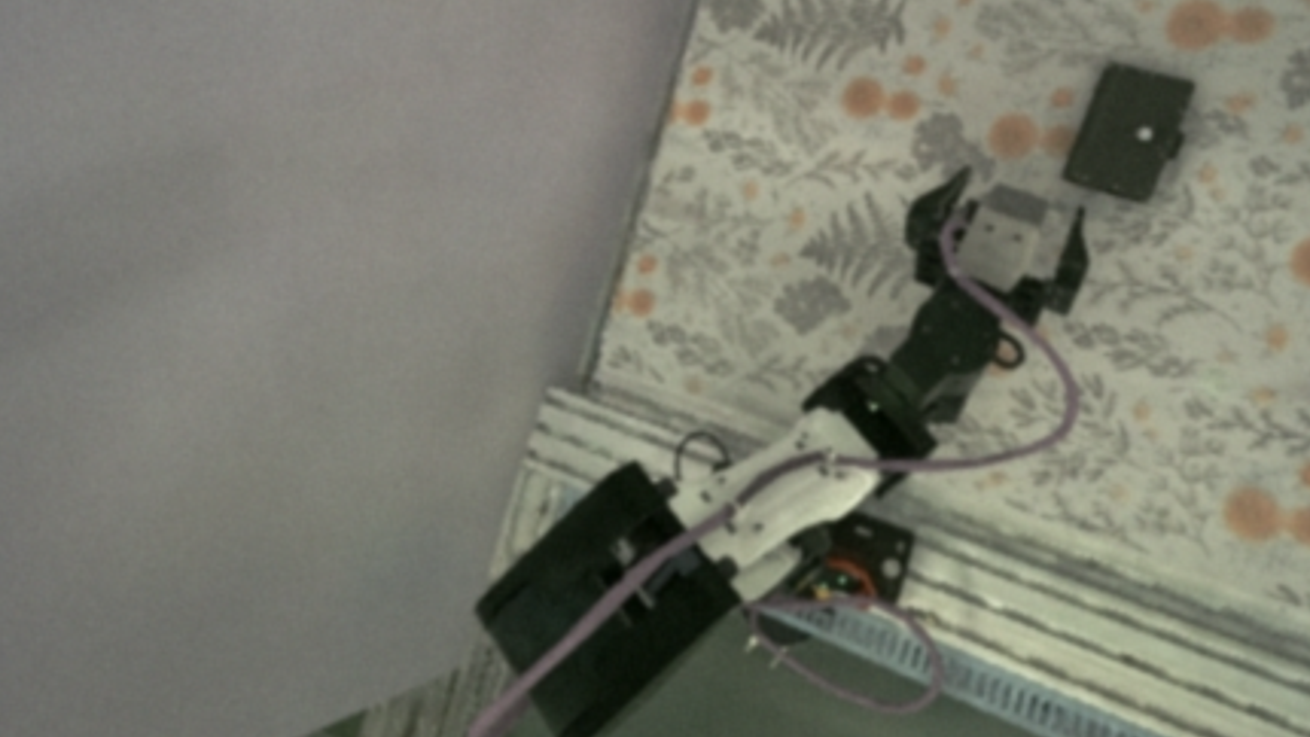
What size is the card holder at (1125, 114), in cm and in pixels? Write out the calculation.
Physical size ~ 10.9 cm
Opposite edges: (1111, 194), (1148, 70)
Size in pixels = sqrt((1148 - 1111)**2 + (194 - 70)**2) = 129 px
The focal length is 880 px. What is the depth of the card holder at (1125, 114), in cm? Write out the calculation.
Distance = focal length * physical size / size in pixels = 880 * 10.9 / 129 = 74.4 cm
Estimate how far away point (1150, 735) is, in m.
0.69
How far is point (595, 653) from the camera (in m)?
0.44
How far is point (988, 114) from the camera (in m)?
0.80
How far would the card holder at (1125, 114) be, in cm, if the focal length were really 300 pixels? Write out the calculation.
Distance = focal length * physical size / size in pixels = 300 * 10.9 / 129 = 25.3 cm
